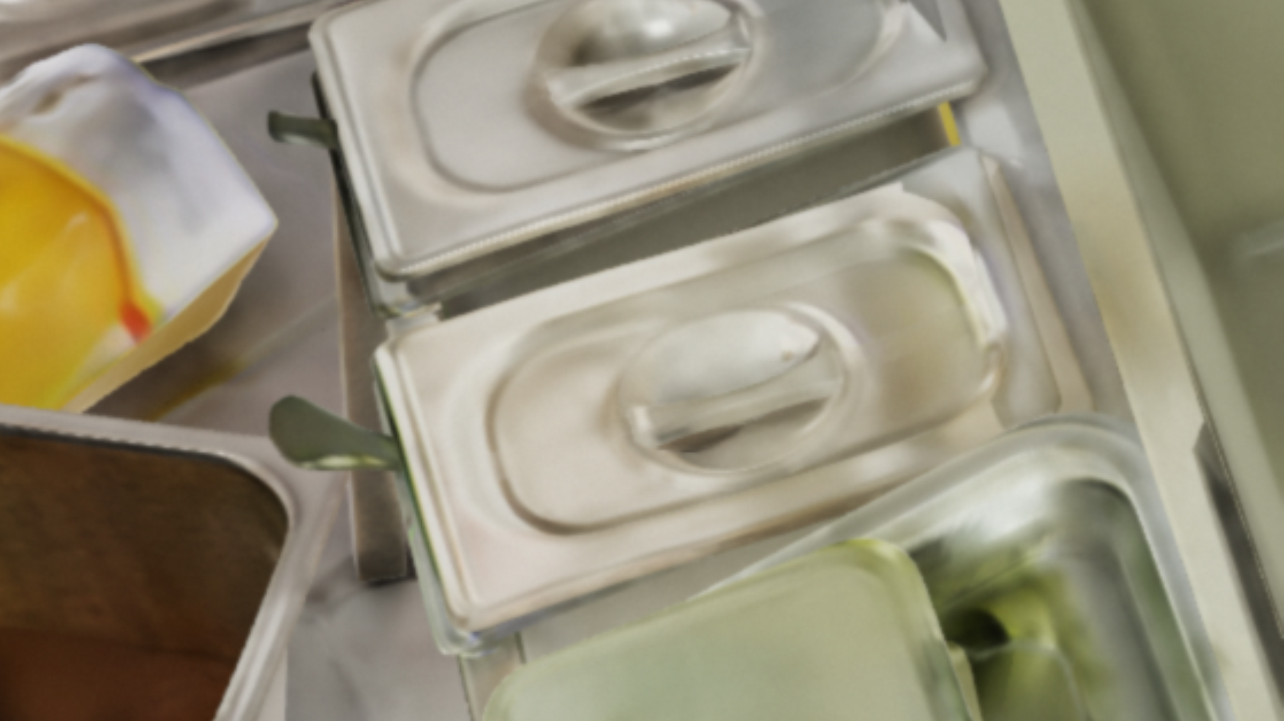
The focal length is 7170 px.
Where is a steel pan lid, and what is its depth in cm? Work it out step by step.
Pixel: (763, 393)
Opposite edges: (408, 491), (989, 308)
Size in pixels = √((989 − 408)² + (491 − 308)²) = 609 px
Physical size ≈ 16.1 cm
Distance from the camera = focal length × physical size / size in pixels = 7170 × 16.1 / 609 = 189.6 cm
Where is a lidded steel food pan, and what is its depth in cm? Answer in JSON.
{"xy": [1025, 393], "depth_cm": 186.5}
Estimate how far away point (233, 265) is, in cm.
225.3
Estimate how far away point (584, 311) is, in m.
1.926
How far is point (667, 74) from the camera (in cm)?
199.5
